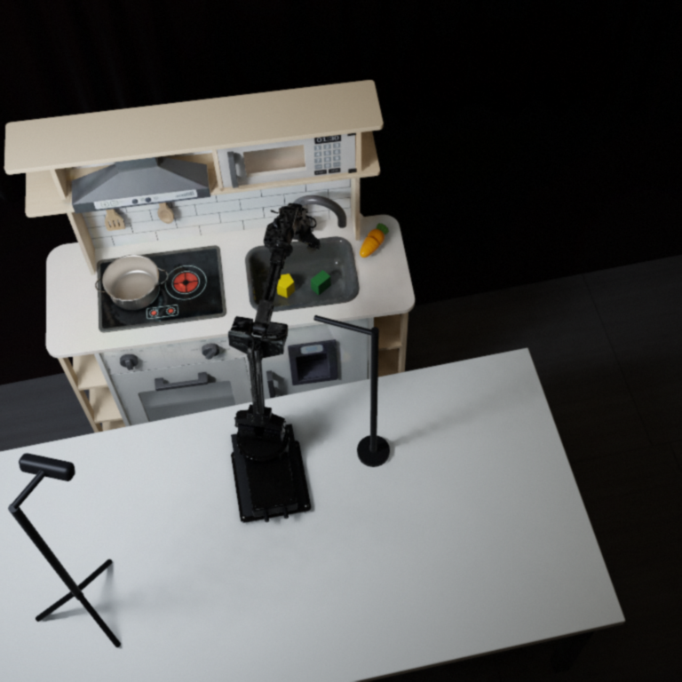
the silver pot @ x=137, y=288 observed depth	2.34 metres
distance from camera to the microwave door @ x=239, y=166	2.09 metres
the orange carrot @ x=376, y=239 depth from viewpoint	2.36 metres
lens-to-tap spout @ x=321, y=199 distance	2.28 metres
pixel x=297, y=556 camera range	2.13 metres
less depth (pixel x=368, y=322 vs pixel x=570, y=306)	pixel x=368, y=322
depth separation pixel x=233, y=107 to pixel x=483, y=348	0.82 metres
depth reading for pixel x=543, y=457	2.23 metres
